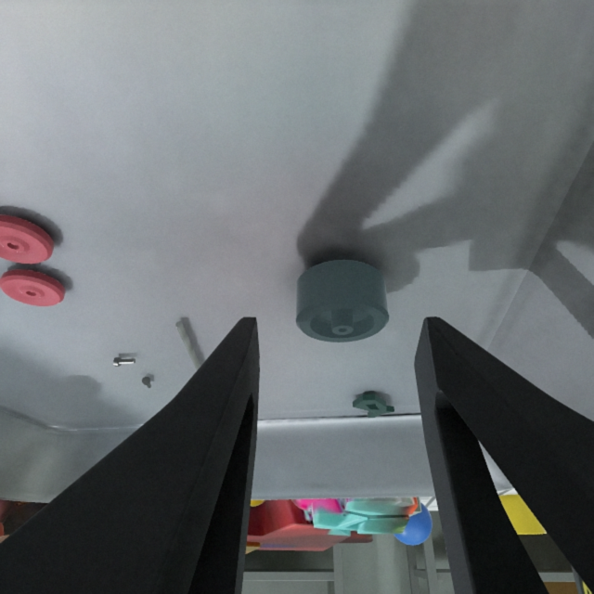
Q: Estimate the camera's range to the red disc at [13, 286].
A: The red disc at [13, 286] sits 10.2 centimetres from the camera.
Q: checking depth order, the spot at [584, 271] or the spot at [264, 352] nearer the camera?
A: Between the spot at [584, 271] and the spot at [264, 352], the one more in the foreground is the spot at [584, 271].
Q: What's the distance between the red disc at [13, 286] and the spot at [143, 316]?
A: Measured point to point, the red disc at [13, 286] and the spot at [143, 316] are 3.2 centimetres apart.
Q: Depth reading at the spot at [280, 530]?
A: The distance from the camera to the spot at [280, 530] is 28.7 centimetres.
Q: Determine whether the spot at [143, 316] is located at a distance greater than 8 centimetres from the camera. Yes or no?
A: yes
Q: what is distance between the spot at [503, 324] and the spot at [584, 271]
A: From the spot at [503, 324] to the spot at [584, 271] it is 4.0 centimetres.
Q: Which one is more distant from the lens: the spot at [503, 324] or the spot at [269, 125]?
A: Measured from the camera, the farther of the spot at [503, 324] and the spot at [269, 125] is the spot at [503, 324].
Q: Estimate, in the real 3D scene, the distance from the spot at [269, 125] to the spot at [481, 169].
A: Measured in 3D, the distance from the spot at [269, 125] to the spot at [481, 169] is 3.7 centimetres.
